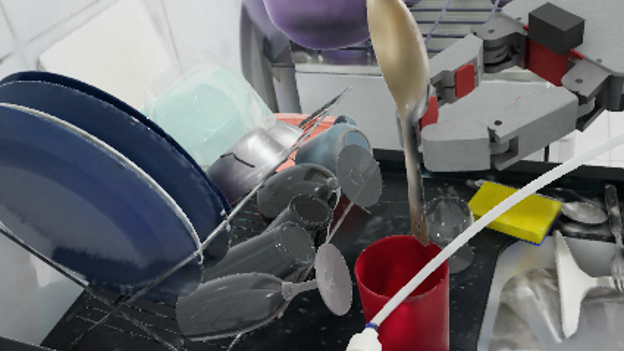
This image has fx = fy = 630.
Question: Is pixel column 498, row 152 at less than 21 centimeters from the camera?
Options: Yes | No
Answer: No

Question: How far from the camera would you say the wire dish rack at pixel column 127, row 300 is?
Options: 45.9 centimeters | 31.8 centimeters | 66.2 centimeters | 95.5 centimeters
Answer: 66.2 centimeters

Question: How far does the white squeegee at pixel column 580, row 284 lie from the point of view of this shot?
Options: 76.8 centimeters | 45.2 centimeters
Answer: 76.8 centimeters

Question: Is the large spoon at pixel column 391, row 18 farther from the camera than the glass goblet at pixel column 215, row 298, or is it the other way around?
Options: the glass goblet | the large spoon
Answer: the glass goblet

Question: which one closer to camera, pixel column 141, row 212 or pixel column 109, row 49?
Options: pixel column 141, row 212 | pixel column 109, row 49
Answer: pixel column 141, row 212

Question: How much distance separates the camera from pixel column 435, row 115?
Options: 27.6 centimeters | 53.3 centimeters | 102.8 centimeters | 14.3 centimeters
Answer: 53.3 centimeters

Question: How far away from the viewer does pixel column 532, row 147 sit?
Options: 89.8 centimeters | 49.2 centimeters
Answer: 49.2 centimeters

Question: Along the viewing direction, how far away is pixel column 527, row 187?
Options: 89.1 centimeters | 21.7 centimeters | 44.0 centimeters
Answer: 44.0 centimeters

